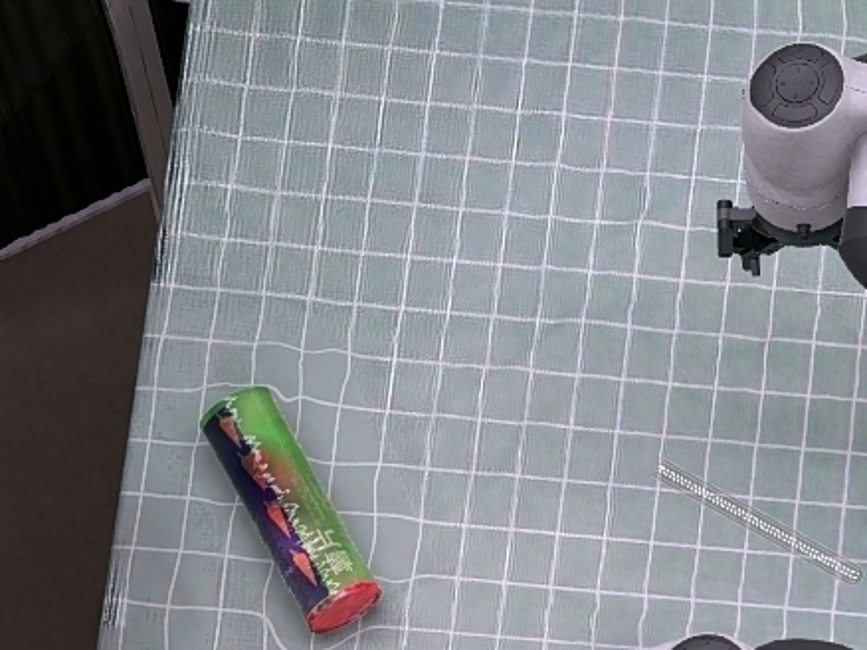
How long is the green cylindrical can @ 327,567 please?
0.21 m
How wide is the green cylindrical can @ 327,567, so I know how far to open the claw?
0.06 m
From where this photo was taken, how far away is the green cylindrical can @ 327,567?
4.62 m
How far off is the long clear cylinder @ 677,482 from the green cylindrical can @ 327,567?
0.30 m
